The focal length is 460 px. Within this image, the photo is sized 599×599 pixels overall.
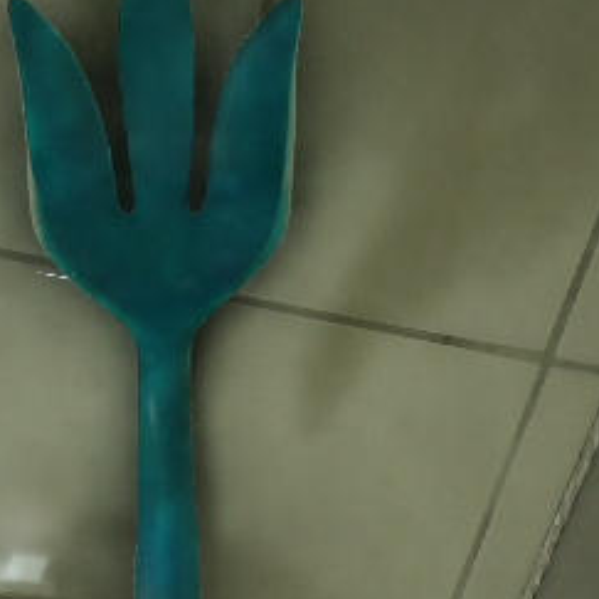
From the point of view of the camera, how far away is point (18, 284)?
0.112 meters

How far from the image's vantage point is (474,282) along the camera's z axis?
15.5cm

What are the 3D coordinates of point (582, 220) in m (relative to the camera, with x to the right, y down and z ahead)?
(0.076, -0.019, 0.163)

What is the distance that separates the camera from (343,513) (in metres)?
0.149

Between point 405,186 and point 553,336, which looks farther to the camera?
point 553,336

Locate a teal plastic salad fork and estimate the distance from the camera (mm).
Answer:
[161, 269], 117 mm

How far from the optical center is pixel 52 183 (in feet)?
0.335

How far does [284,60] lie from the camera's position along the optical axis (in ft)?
0.348

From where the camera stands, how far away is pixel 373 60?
0.138 metres

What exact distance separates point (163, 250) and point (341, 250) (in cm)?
5.1

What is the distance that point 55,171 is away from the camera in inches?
4.01

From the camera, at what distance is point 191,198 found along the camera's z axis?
0.413 ft

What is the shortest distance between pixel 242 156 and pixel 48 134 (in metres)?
0.046

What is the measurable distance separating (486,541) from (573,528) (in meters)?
0.027

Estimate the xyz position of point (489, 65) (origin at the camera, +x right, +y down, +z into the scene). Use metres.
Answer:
(0.045, -0.059, 0.149)

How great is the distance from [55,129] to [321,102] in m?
0.070
